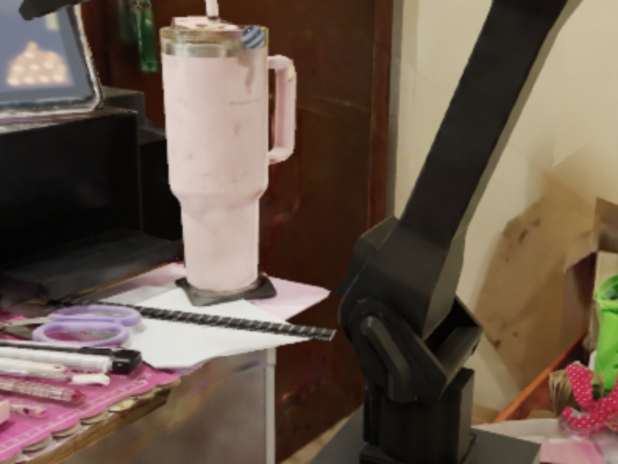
farther from viewpoint the pink tumbler at pixel (197, 71) vs the clear pen at pixel (44, 391): The pink tumbler.
the white paper at pixel (189, 346) z distance from camera: 80 cm.
the purple scissors at pixel (60, 321) camera depth: 82 cm.
depth at the spot at (465, 416): 59 cm.
lens-to-spot at (42, 135) distance: 88 cm.
the spot at (131, 247) depth: 93 cm.
